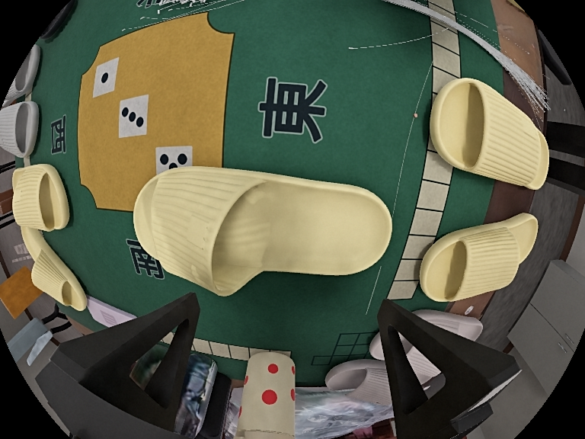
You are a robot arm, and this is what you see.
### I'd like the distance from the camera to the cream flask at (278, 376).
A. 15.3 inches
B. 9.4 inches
B.

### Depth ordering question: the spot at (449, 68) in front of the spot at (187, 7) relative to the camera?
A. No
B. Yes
A.

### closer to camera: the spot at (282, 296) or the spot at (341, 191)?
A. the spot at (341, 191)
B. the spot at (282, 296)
A.

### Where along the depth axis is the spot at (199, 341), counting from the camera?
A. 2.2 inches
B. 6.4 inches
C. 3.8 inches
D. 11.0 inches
D.

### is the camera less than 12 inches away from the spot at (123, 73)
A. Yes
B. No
A.

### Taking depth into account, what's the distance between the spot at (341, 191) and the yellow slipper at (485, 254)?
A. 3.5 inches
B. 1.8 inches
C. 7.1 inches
C.

